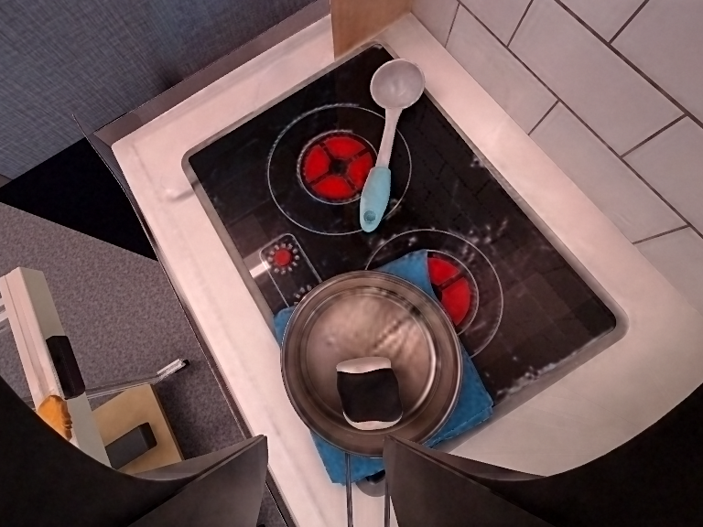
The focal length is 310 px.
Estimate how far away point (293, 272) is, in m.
0.219
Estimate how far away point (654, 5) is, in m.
0.135
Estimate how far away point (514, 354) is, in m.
0.192
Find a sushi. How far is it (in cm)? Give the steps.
Location: (363, 378)
Edges: (339, 398), (399, 388)
Apparent size = √((399 - 339)² + (398 - 388)²) = 61 px
Real size ≈ 3.3 cm
Distance from the camera = focal length · real size / apparent size = 310 · 3.3 / 61 = 16.8 cm
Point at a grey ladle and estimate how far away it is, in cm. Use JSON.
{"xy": [404, 76], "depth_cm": 23.2}
